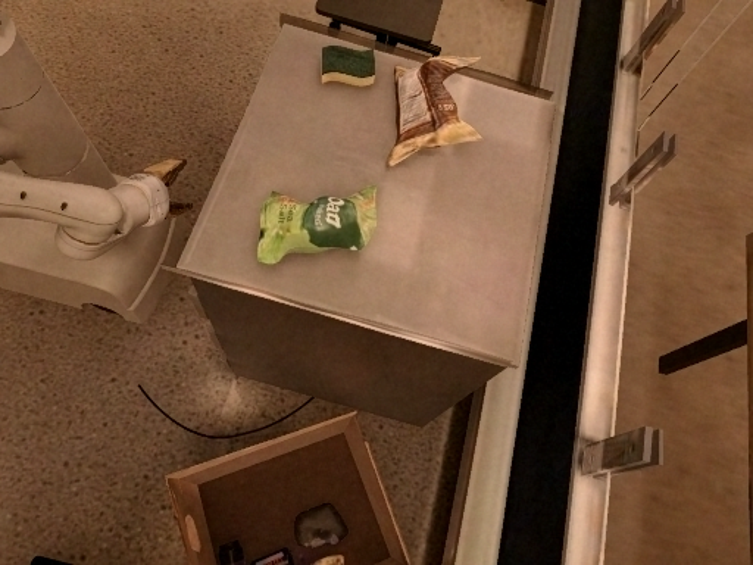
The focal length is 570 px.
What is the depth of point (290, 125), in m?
1.120
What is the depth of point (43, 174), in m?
1.208
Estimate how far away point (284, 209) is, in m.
0.968
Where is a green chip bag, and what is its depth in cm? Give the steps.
Location: (287, 221)
Edge pixels: (260, 228), (376, 221)
Apparent size = sqrt((376 - 260)**2 + (228 - 221)**2) = 116 px
Physical size ~ 20.1 cm
Distance = focal length * physical size / apparent size = 570 * 20.1 / 116 = 98.8 cm
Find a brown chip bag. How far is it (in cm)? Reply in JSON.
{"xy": [421, 87], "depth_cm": 111.8}
